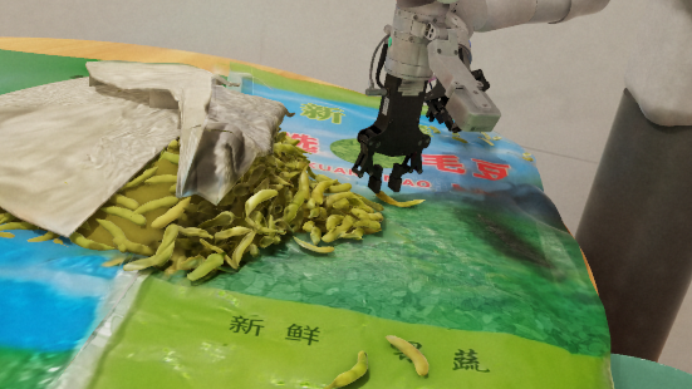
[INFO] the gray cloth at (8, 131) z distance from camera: 775 mm
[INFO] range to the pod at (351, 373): 575 mm
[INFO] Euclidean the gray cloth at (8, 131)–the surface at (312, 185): 334 mm
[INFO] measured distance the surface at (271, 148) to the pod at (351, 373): 287 mm
